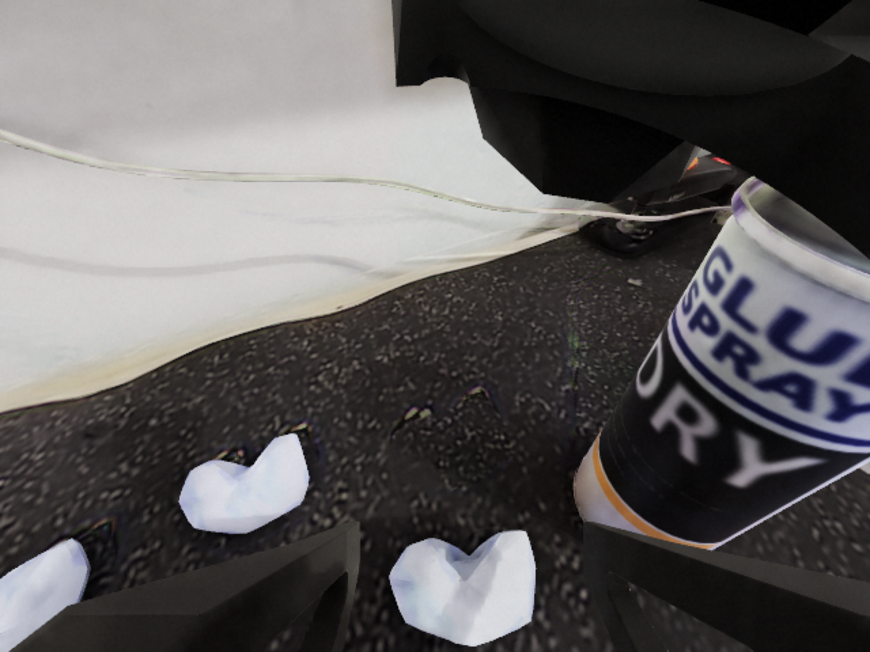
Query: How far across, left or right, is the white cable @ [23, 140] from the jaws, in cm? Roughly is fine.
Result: 16 left
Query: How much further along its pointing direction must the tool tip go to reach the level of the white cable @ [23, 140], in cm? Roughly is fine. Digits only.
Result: 2
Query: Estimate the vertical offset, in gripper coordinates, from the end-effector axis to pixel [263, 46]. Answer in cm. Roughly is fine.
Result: 21 up
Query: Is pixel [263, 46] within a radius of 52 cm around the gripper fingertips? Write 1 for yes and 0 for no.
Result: 1
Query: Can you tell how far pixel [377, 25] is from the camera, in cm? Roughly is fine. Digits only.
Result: 22
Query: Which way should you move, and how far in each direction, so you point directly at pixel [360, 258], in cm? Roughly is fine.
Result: 7 left / 12 up
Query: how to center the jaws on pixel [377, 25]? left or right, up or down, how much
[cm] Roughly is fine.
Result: 4 left / 24 up
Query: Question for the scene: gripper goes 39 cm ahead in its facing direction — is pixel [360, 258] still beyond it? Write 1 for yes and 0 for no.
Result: 0
